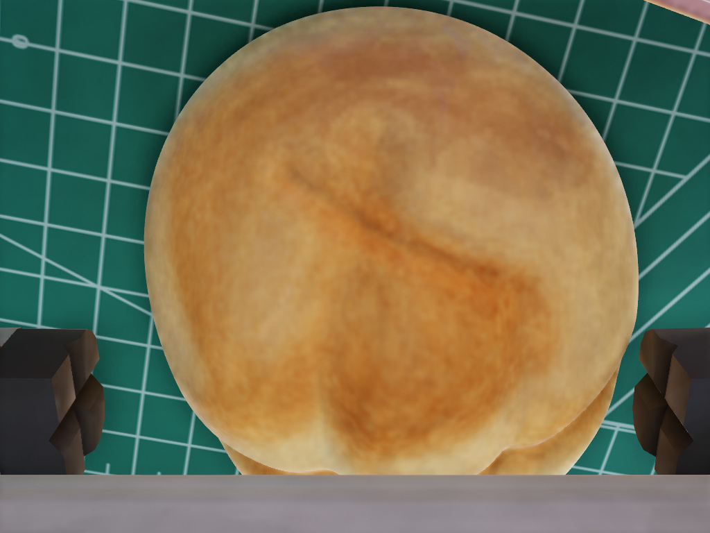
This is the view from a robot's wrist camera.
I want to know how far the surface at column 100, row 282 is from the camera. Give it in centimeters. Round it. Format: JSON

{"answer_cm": 15}

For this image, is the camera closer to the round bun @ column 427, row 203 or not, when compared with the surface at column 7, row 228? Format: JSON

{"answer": true}

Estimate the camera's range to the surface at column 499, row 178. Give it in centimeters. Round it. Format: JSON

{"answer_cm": 10}

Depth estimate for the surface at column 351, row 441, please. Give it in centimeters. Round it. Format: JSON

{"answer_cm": 11}

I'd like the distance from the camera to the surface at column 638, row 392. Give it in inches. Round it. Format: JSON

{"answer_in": 5}

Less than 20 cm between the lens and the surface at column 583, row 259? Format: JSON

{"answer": true}

